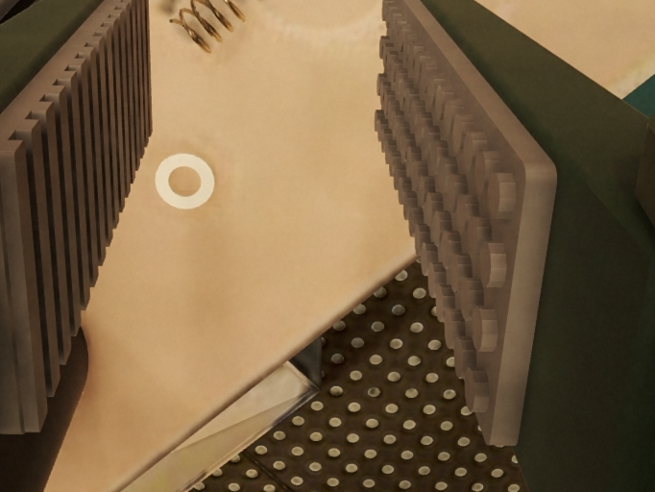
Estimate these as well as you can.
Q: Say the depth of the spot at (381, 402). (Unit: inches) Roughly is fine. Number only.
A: 48
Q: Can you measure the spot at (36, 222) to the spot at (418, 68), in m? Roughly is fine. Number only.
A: 0.04
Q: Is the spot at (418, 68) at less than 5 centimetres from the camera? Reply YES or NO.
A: NO
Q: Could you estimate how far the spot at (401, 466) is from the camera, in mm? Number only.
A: 1261
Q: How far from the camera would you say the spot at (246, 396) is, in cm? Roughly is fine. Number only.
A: 98
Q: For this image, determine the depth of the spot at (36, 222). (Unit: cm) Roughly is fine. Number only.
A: 6
